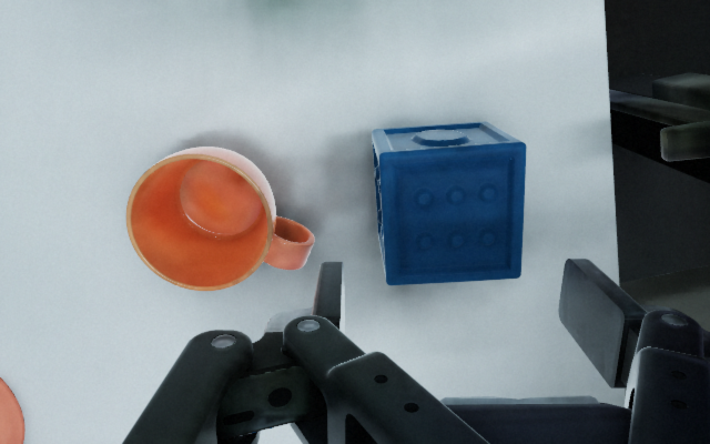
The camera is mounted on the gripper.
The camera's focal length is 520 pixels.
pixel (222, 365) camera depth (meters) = 0.103
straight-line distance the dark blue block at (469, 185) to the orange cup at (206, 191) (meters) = 0.123
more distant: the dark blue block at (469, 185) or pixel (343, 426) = dark blue block at (469, 185)
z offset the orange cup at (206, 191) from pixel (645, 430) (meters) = 0.164
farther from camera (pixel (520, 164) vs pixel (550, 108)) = pixel (550, 108)
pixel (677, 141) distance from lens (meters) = 0.213
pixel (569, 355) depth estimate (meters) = 0.281
